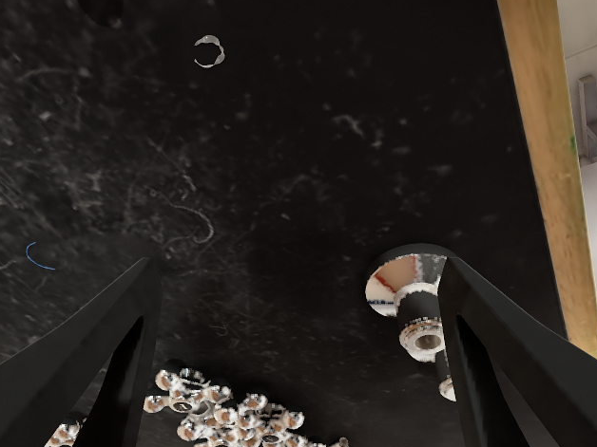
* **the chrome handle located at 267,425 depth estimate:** 0.34 m
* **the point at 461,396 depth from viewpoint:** 0.11 m
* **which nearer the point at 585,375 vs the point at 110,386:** the point at 585,375
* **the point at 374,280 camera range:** 0.25 m
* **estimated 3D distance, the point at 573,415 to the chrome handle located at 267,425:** 0.30 m
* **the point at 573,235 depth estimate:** 0.24 m
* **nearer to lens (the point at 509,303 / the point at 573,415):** the point at 573,415
